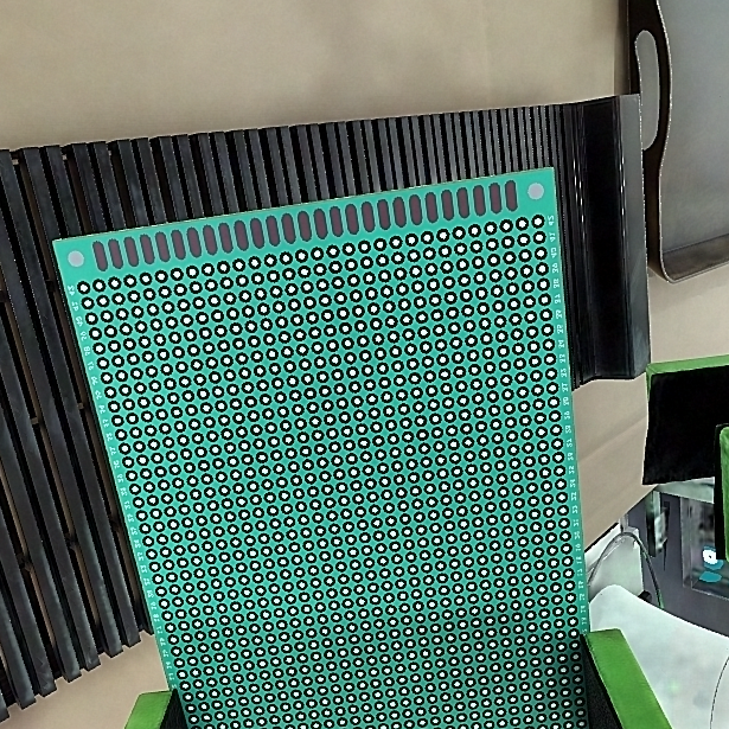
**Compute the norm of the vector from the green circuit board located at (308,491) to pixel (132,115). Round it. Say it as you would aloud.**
twenty-one centimetres

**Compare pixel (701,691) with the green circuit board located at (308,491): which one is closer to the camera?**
the green circuit board located at (308,491)

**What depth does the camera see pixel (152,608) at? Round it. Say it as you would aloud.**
thirteen centimetres

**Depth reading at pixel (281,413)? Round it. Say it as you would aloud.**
twelve centimetres

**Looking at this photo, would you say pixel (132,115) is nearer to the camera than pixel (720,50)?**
yes

